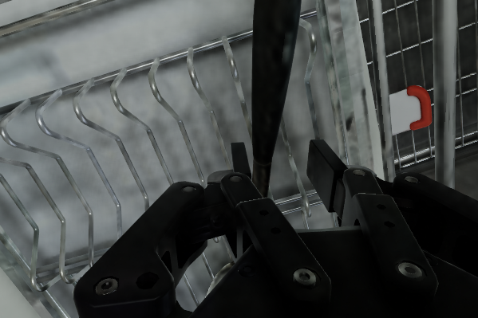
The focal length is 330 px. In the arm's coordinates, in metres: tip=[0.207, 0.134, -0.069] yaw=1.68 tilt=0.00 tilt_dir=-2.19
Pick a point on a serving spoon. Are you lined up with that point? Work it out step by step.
Serving spoon: pixel (269, 94)
Spot straight below the gripper: (268, 140)
Error right in the image ≈ -0.002 m
Error up in the image ≈ 0.029 m
Image right, in the arm's axes = (cos(yaw), sin(yaw)) = (cos(1.68), sin(1.68)) = (-0.109, 0.994)
Image up, in the arm's axes = (-sin(yaw), cos(yaw)) = (-0.994, -0.109)
Move = error right × image right + error up × image up = -0.002 × (-0.109, 0.994) + 0.029 × (-0.994, -0.109) = (-0.029, -0.005) m
New position = tip + move = (0.207, 0.134) + (-0.029, -0.005) = (0.178, 0.129) m
Distance to move = √((-0.029)² + (-0.005)²) = 0.029 m
Lined up (within 0.02 m)? 0.029 ≥ 0.02, so no
